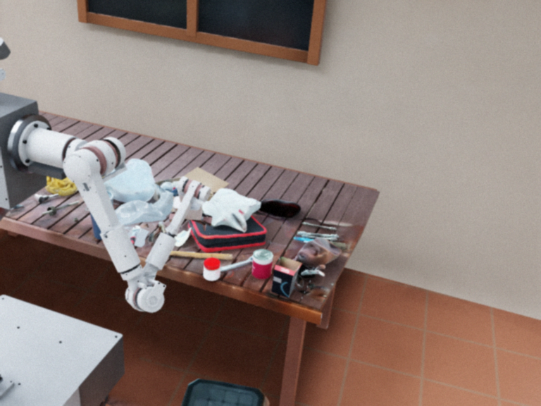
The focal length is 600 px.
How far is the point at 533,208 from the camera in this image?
2.88 m

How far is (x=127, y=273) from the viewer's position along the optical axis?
1.59 metres

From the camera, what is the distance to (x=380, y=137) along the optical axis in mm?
2984

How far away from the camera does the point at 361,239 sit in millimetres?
3285

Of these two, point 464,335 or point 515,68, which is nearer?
point 515,68

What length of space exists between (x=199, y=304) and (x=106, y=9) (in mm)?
1632

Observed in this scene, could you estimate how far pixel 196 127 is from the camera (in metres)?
3.32

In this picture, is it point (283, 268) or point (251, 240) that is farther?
point (251, 240)

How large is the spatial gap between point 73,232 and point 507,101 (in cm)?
195.7

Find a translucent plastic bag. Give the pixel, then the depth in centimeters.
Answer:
(127,210), 232.6 centimeters

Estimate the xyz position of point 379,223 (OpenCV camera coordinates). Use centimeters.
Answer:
(58.6, 11.2, 320.4)

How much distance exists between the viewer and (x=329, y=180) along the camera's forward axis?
2774 mm

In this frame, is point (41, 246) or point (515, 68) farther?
point (41, 246)

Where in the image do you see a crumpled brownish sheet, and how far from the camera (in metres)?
(311, 253), 2.063 metres

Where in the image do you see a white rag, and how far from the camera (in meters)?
[227,208], 2.204 meters

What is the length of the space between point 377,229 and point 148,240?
57.27 inches

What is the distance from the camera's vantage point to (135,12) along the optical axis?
3.11m

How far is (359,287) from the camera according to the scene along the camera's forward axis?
10.669 feet

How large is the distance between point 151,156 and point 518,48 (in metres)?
1.72

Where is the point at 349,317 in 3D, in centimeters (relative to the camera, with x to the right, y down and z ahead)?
(40.0, 58.3, 303.3)
